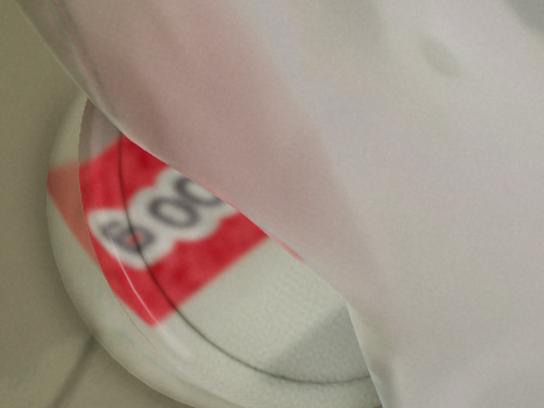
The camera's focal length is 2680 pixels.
How far does the surface at [217, 28] lie from the point of view of this shot?
Answer: 525 millimetres
Which is farther out, the surface at [194, 257] or the surface at [303, 10]?
Answer: the surface at [194, 257]
From the camera, how far is the surface at [168, 295]?
Answer: 594 millimetres
Is the surface at [506, 173] at less than 340 millimetres from the camera?
Answer: no
How far away does the surface at [537, 237] sit from the point where this was shot?
Answer: 523 millimetres
